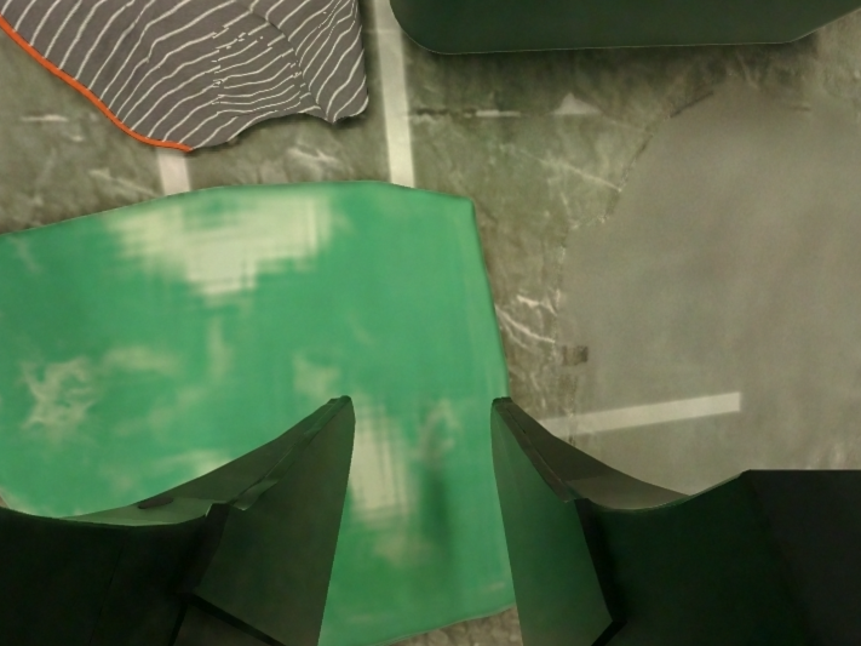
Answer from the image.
### Point (848, 102): left or right of the hand?
That's right.

### Does point (144, 395) lie on the left-hand or right-hand side of the gripper?
Left.

### What distance along the pointing axis separates the jaws from point (144, 395)?
Roughly 0.048 m.

